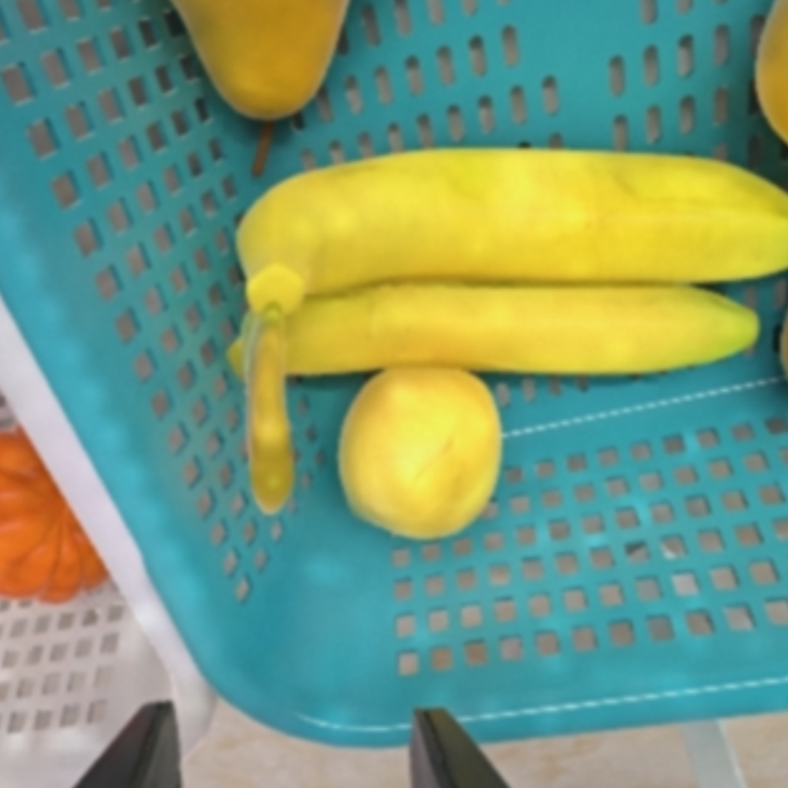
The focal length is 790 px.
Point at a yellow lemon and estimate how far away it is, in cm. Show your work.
Location: (420, 470)
Endpoints: (420, 366), (420, 539)
Size in pixels = 539 - 366 = 173 px
Real size ≈ 5.4 cm
Depth = focal length × real size / size in pixels = 790 × 5.4 / 173 = 24.7 cm
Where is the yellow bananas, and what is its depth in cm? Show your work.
Location: (603, 282)
Endpoints: (228, 363), (765, 178)
Size in pixels = √((765 - 228)² + (363 - 178)²) = 568 px
Real size ≈ 15.2 cm
Depth = focal length × real size / size in pixels = 790 × 15.2 / 568 = 21.1 cm
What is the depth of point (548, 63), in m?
0.216
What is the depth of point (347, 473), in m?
0.244
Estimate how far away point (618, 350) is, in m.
0.231
